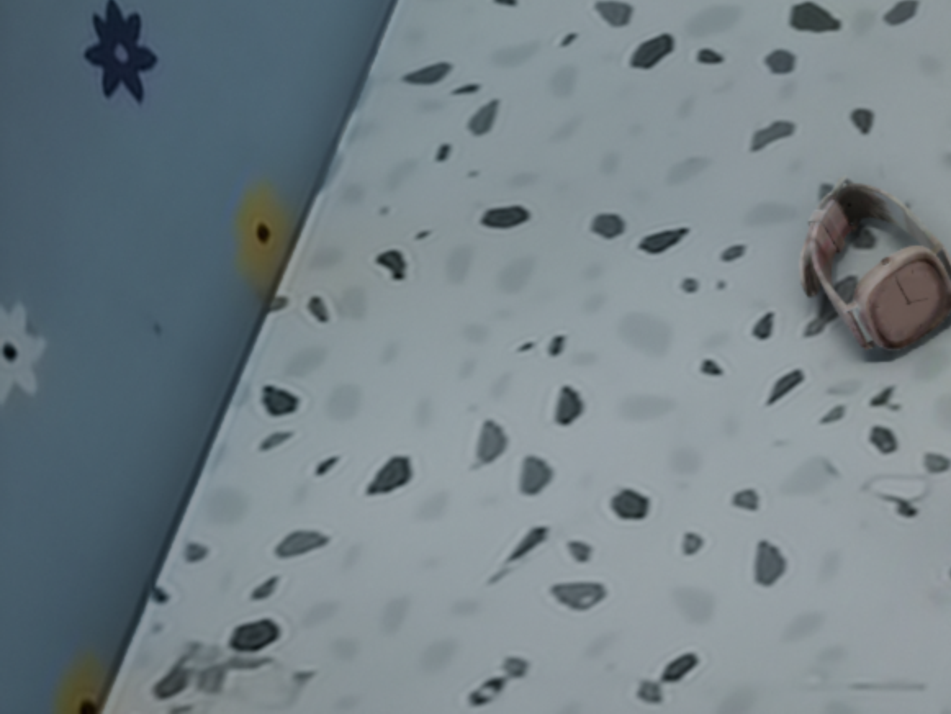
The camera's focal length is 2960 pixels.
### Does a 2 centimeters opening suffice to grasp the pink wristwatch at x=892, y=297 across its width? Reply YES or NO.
NO.

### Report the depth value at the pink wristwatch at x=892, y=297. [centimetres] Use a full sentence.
The camera sees the pink wristwatch at x=892, y=297 at a depth of 100.9 centimeters.

